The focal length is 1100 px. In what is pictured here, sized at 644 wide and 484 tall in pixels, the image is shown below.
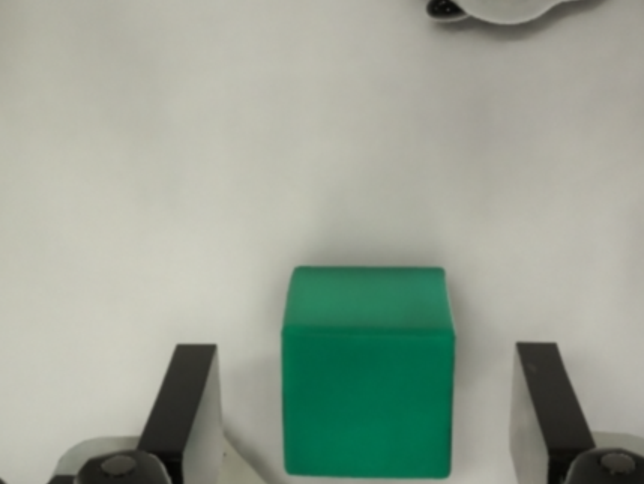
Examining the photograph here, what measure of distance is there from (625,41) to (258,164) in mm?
69

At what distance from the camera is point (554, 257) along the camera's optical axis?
0.679 feet

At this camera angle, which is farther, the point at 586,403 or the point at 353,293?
the point at 586,403

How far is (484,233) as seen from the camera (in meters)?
0.206

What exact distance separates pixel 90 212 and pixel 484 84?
2.99 inches

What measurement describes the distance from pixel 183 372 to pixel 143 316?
4.1 cm

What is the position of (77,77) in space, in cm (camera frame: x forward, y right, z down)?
(19.8, -4.3, -2.9)

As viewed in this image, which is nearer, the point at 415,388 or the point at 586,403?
the point at 415,388

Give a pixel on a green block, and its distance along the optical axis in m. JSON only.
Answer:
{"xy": [388, 378], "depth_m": 0.183}

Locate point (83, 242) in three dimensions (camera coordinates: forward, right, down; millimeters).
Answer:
(209, -45, 0)

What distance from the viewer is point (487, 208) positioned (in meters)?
0.204

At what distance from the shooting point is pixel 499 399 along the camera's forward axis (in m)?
0.218

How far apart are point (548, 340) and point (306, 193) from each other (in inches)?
2.19

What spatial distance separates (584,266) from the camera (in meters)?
0.207

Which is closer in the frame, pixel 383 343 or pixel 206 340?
pixel 383 343

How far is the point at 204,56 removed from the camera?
19.6 centimetres

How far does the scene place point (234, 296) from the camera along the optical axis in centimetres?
21.2

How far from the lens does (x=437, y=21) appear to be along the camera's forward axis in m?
0.192
